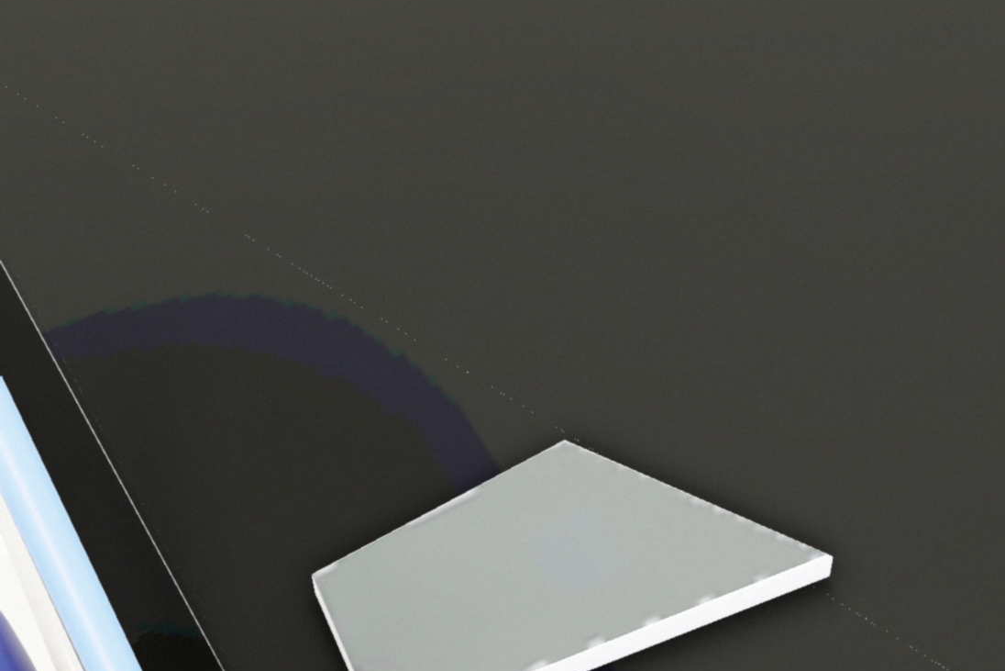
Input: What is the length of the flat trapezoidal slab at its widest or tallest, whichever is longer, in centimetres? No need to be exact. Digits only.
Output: 6
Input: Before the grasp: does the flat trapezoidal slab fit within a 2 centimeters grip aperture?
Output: No.
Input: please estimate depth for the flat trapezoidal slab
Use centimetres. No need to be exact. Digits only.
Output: 37
